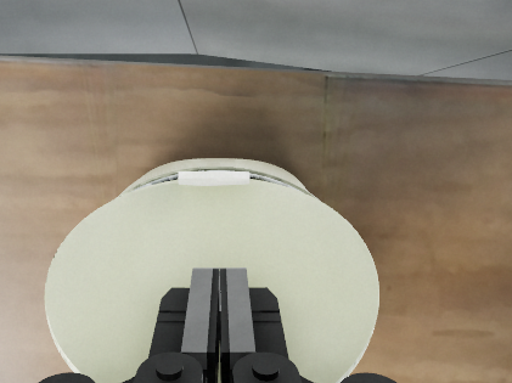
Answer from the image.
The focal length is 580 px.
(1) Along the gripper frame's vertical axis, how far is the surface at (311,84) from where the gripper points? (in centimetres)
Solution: 0.9 up
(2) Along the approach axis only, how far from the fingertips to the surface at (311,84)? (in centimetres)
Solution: 25.3
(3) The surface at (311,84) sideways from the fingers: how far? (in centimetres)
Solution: 5.9 to the right
